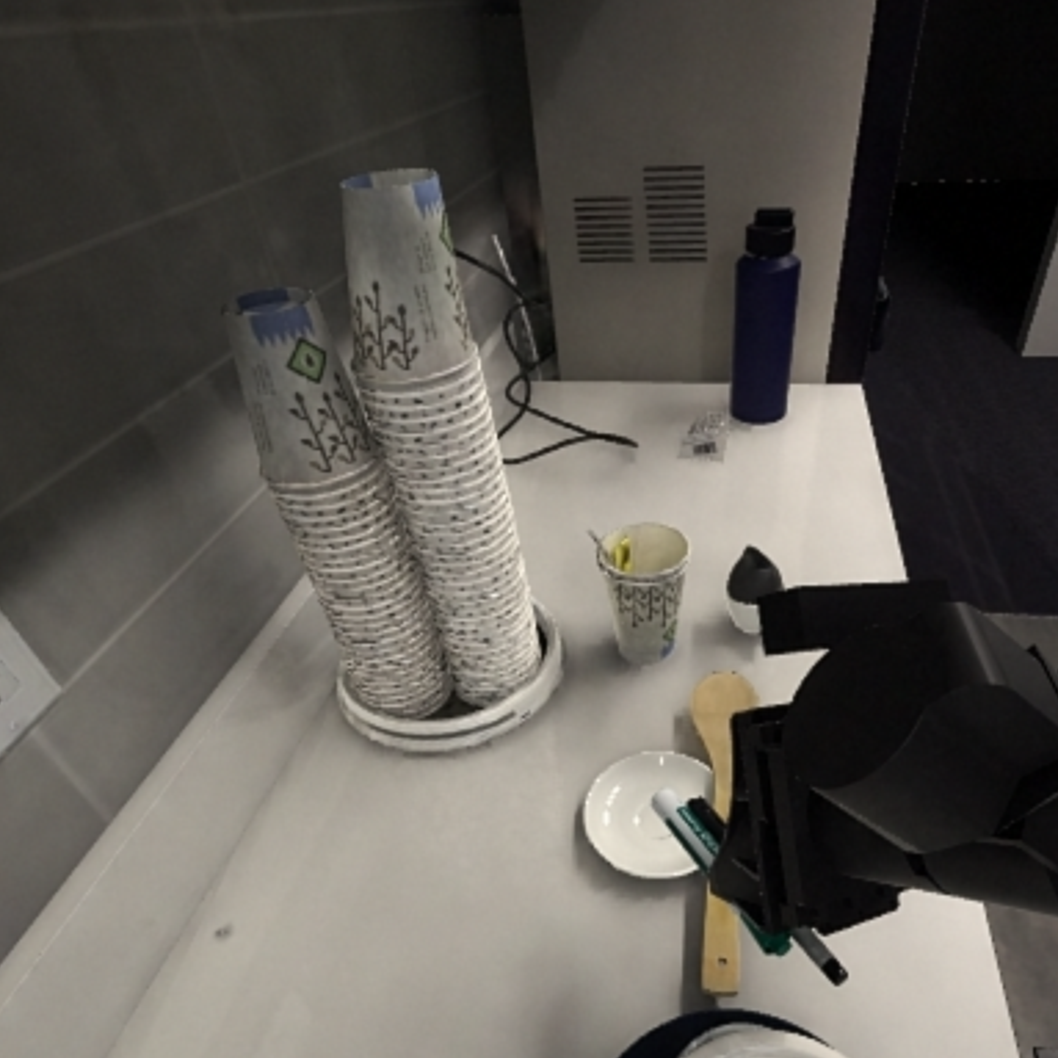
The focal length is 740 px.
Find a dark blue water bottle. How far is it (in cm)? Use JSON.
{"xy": [763, 357], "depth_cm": 108.2}
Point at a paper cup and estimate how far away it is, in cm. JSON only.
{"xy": [656, 606], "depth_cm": 69.6}
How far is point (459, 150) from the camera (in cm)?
104.4
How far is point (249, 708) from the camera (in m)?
0.622
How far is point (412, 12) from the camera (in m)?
0.880
